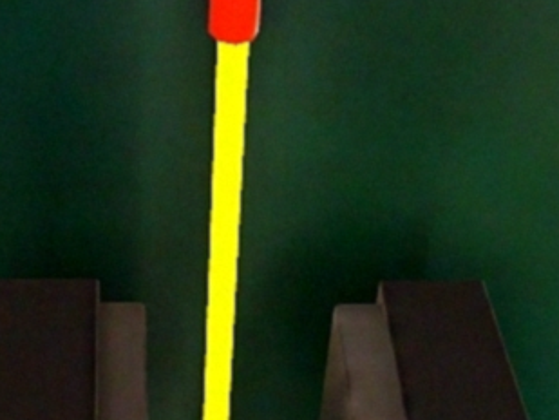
Operator: How much distance lies between point 228,243 and point 234,87, point to point? In cm, please.
Robot: 1.3 centimetres
Operator: How much distance lies between point 223,230 and point 85,323, point to point? In cm, please.
Robot: 1.5 centimetres
Operator: How much distance lies between point 456,355 and point 398,388, point to point? In cm, please.
Robot: 0.4 centimetres
Operator: depth from camera for point 456,355
In cm, please.
Robot: 9.2 centimetres
Operator: What is the distance between the camera and point 398,388? In cm, please.
Robot: 9.0 centimetres
Operator: what depth is point 223,230 at
In cm, please.
Robot: 10.2 centimetres
Operator: Point 85,323: less than 4 centimetres from camera?
Robot: No
